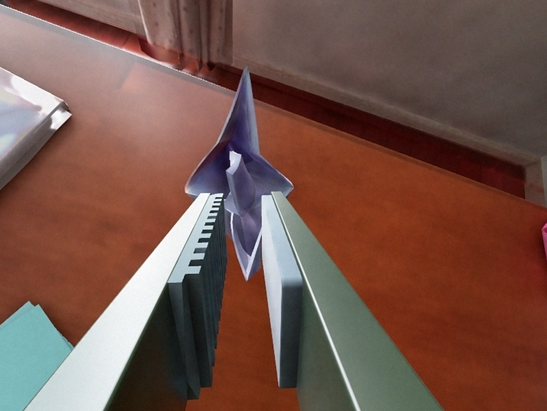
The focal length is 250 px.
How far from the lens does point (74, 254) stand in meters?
0.14

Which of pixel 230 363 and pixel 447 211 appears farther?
pixel 447 211

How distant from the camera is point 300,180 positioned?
18.4 centimetres

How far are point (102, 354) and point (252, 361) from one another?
0.471ft

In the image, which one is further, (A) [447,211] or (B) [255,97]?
(B) [255,97]

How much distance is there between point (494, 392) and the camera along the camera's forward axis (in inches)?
6.74

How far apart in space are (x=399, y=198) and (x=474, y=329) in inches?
4.13

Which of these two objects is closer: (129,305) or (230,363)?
(129,305)

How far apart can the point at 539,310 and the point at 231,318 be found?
0.23 metres

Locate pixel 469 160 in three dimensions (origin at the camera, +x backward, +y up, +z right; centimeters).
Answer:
(-127.9, 21.6, 93.9)

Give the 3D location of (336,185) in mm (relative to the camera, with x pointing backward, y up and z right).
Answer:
(-190, 15, 46)

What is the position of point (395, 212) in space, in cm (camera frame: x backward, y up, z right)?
(-19.5, -0.5, 9.2)

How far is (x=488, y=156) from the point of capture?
1316 mm

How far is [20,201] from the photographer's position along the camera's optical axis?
0.447 ft

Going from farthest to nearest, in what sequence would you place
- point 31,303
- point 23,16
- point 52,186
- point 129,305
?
point 23,16 > point 52,186 > point 31,303 > point 129,305

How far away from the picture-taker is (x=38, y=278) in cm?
12.7

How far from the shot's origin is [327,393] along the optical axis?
0.03 m

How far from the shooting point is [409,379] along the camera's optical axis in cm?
2.1

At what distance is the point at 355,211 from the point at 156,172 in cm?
14.5

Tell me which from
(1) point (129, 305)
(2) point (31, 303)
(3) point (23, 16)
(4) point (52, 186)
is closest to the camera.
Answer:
(1) point (129, 305)

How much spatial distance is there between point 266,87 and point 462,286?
1126mm

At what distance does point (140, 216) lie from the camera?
5.91 inches

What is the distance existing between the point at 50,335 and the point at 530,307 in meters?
0.32
